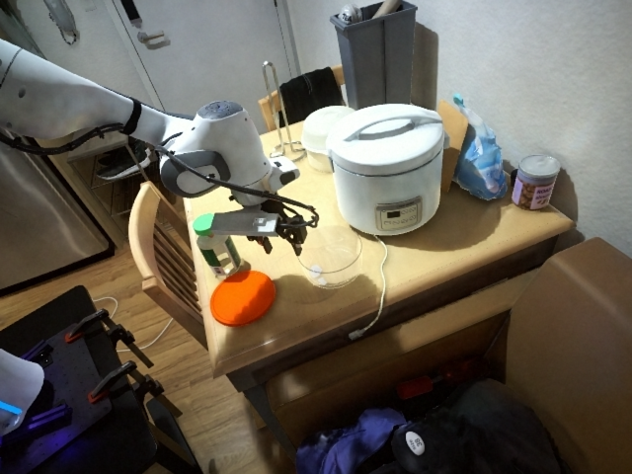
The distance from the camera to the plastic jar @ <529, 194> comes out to 919mm.
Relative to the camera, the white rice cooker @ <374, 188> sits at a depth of 847mm.
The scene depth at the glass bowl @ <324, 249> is 969mm.
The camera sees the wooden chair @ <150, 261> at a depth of 965mm.
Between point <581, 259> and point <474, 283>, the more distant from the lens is point <474, 283>.
